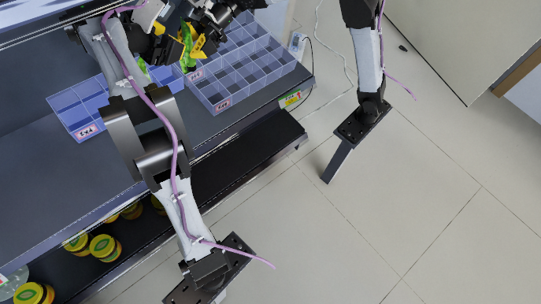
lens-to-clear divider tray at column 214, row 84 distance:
94.4 cm
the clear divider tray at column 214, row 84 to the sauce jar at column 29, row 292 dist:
72.2 cm
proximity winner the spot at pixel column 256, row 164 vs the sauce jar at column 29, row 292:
the sauce jar at column 29, row 292
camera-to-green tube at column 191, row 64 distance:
85.7 cm
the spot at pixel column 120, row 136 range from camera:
42.8 cm
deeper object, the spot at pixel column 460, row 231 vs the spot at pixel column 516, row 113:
the spot at pixel column 516, row 113
